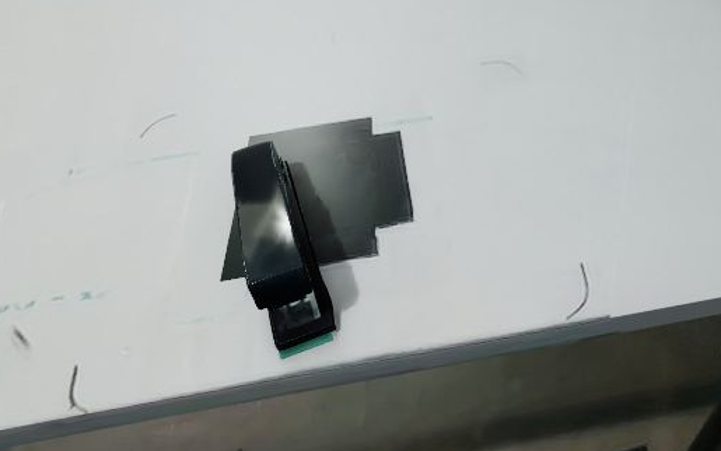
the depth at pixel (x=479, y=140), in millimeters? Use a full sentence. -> Measured from the camera, pixel (x=479, y=140) is 488 millimeters away.
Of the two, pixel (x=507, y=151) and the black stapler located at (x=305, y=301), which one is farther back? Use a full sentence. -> Of pixel (x=507, y=151) and the black stapler located at (x=305, y=301), the one with the larger depth is pixel (x=507, y=151).
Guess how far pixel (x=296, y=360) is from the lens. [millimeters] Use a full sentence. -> The distance from the camera to pixel (x=296, y=360) is 393 millimeters.
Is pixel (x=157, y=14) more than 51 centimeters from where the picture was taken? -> Yes.
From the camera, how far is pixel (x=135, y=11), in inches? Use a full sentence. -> Pixel (x=135, y=11) is at a depth of 27.7 inches.
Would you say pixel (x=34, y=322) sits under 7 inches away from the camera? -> No.
